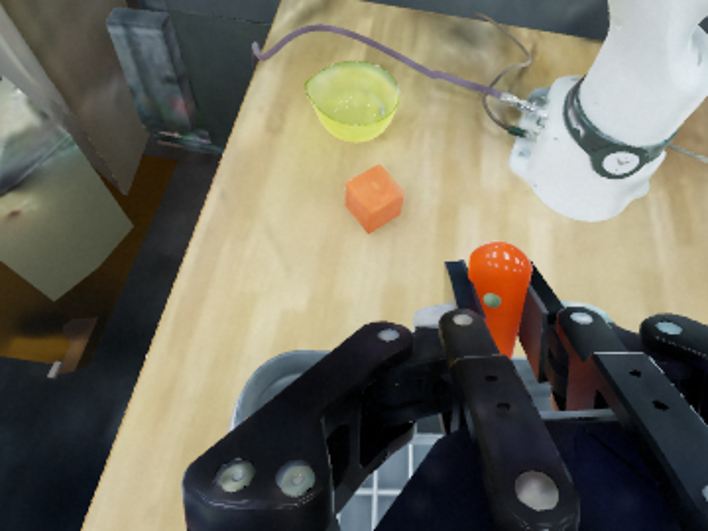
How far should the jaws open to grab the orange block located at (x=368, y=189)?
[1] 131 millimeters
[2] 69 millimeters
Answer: 2
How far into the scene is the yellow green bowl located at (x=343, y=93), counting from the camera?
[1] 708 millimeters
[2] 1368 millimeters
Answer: 1
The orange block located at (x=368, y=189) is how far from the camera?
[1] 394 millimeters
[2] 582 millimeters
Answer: 2
